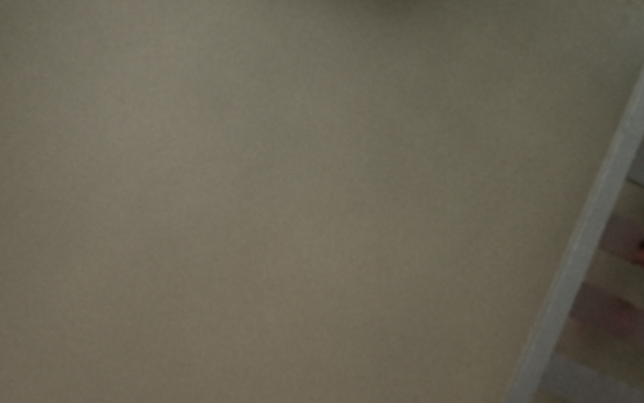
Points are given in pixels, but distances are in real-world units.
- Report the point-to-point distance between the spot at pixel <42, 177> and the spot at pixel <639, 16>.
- 48.2 inches.
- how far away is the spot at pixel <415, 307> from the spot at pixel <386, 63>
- 19.3 inches.
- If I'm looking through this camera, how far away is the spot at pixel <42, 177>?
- 44.9 inches.
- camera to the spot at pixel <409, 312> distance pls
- 42.0 inches.
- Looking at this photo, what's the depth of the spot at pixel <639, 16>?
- 41.1 inches.
